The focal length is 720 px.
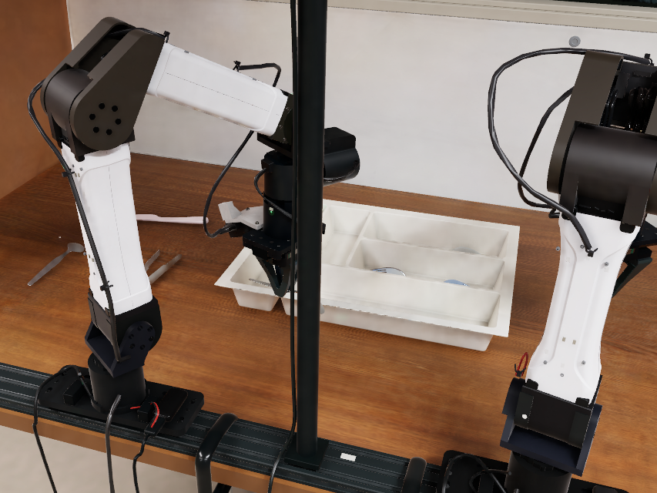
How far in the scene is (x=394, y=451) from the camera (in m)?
0.878

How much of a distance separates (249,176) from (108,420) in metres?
0.810

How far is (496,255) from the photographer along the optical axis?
1.279 m

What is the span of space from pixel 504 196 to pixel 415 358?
53.8 cm

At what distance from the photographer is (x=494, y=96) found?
0.617 m

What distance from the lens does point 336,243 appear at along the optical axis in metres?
1.307

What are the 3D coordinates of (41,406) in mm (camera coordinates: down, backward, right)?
(201, -900, -360)

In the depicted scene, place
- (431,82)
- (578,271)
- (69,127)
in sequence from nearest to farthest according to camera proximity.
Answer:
(578,271)
(69,127)
(431,82)

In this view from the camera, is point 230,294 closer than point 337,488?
No

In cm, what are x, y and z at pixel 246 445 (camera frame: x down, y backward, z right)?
(23.5, -85.3, -9.7)

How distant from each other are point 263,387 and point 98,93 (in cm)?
46.4

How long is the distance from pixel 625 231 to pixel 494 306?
510 millimetres

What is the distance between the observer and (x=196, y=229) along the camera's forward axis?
134.2cm

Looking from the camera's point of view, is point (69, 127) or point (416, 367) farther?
point (416, 367)

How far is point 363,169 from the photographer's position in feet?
4.935

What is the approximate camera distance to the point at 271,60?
1446mm

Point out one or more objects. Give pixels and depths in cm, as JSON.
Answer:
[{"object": "silver utensil", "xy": [42, 272], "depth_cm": 118.7}, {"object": "plastic knife", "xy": [184, 220], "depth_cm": 135.6}]

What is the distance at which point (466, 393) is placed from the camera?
0.972 meters
